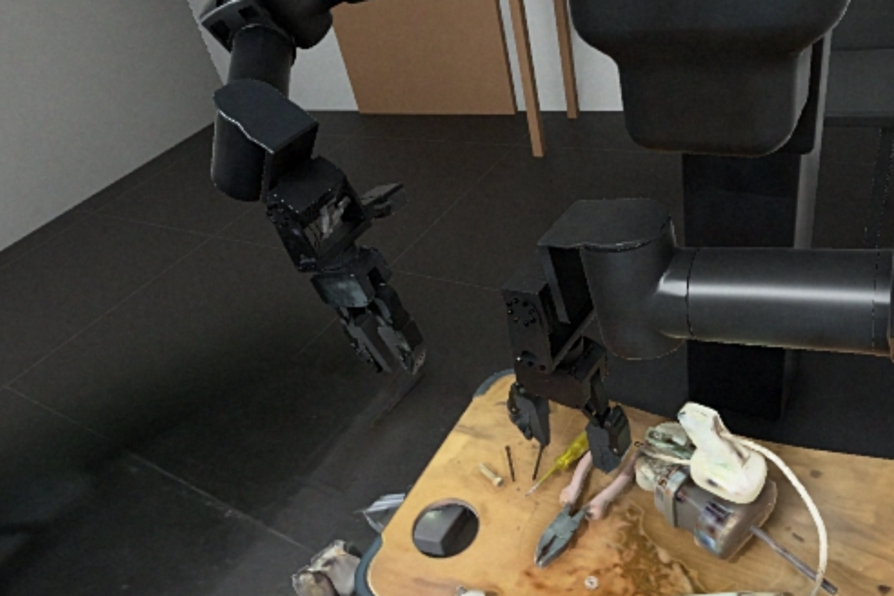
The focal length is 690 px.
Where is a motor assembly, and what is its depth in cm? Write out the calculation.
Location: (720, 484)
Endpoints: (695, 542), (766, 468)
Span in the image = √((766 - 695)² + (542 - 468)²) = 103 px
True span ≈ 10.2 cm
Depth = focal length × true span / span in the image = 690 × 10.2 / 103 = 68.3 cm
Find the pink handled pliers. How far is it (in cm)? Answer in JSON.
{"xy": [556, 533], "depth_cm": 74.5}
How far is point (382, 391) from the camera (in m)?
1.785
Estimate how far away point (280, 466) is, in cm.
165.1
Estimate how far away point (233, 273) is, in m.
2.476
